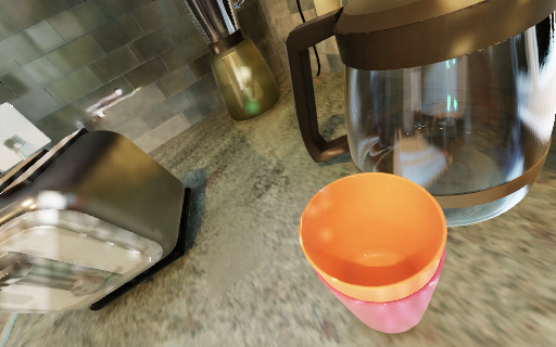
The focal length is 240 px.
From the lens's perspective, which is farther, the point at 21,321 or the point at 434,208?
the point at 21,321

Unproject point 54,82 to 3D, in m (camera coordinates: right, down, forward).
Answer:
(-0.498, -0.202, 0.531)

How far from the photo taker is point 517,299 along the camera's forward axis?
16.3 centimetres

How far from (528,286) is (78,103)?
2.622 feet

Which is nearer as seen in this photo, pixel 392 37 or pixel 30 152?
pixel 392 37

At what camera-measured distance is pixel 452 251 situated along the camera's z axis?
201 millimetres

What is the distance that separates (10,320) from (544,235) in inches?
24.31

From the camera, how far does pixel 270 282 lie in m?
0.244

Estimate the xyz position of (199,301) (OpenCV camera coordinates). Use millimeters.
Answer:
(-86, 141, 260)

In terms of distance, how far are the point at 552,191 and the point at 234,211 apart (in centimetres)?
33.4

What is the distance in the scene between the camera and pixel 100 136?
26.9 cm

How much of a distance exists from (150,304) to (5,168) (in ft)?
1.846

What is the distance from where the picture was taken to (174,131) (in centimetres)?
69.2

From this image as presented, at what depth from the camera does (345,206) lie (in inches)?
6.94

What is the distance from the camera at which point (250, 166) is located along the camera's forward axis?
0.420m

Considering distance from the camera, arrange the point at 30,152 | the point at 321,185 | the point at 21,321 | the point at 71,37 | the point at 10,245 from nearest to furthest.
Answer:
the point at 10,245
the point at 321,185
the point at 21,321
the point at 71,37
the point at 30,152

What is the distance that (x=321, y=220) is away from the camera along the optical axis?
0.170 m
